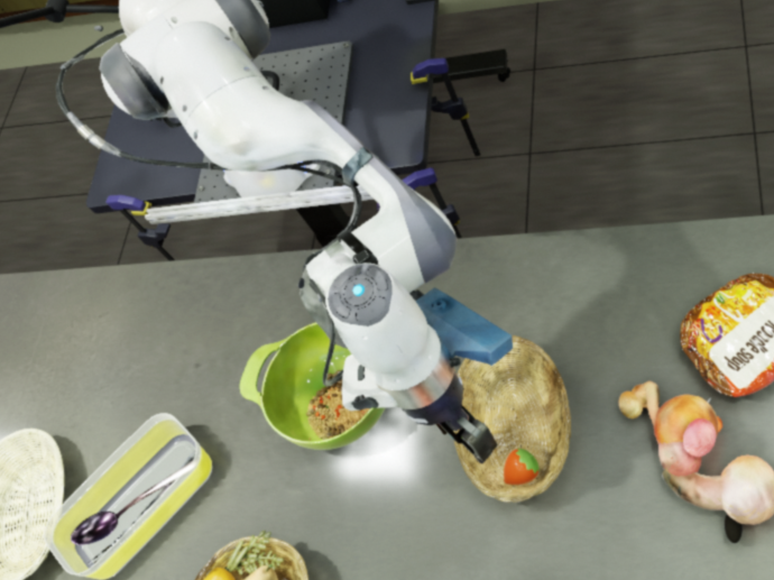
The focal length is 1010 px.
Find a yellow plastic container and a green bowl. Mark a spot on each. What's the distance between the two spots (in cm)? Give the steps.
Yellow plastic container: pixel (100, 494), depth ≈ 147.2 cm
Green bowl: pixel (284, 415), depth ≈ 146.4 cm
Offset in the image plane ≈ 29.4 cm
Depth offset = 147.2 - 146.4 = 0.8 cm
Distance = sqrt(offset in the image plane^2 + depth offset^2) = sqrt(29.4^2 + 0.8^2) = 29.4 cm
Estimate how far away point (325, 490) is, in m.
1.426
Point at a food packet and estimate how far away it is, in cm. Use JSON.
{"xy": [766, 332], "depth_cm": 135.7}
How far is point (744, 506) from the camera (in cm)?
122.5
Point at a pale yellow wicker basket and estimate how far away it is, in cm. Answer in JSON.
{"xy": [14, 559], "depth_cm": 147.7}
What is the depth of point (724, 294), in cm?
140.5
